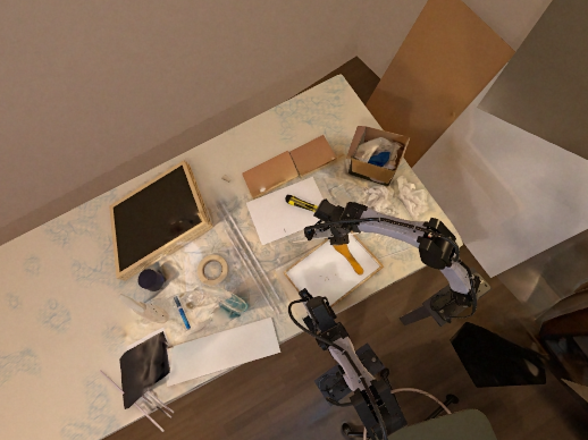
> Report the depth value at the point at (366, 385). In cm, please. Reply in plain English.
Looks like 84 cm.
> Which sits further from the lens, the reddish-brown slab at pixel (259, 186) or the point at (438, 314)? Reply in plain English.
The reddish-brown slab at pixel (259, 186) is further.
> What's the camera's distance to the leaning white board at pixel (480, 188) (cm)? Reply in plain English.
Approximately 183 cm.
